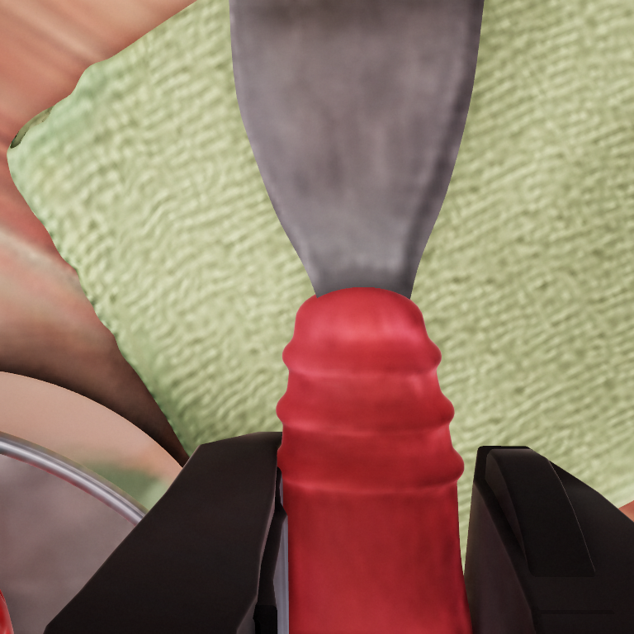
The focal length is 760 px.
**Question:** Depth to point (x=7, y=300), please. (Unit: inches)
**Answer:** Approximately 4.7 inches.

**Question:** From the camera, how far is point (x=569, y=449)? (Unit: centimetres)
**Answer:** The depth is 12.4 centimetres.

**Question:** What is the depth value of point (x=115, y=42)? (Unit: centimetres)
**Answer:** 10.8 centimetres, roughly.

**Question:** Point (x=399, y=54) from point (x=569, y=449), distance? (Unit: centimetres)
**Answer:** Straight line: 7.6 centimetres.

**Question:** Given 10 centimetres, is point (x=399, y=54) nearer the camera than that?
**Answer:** yes

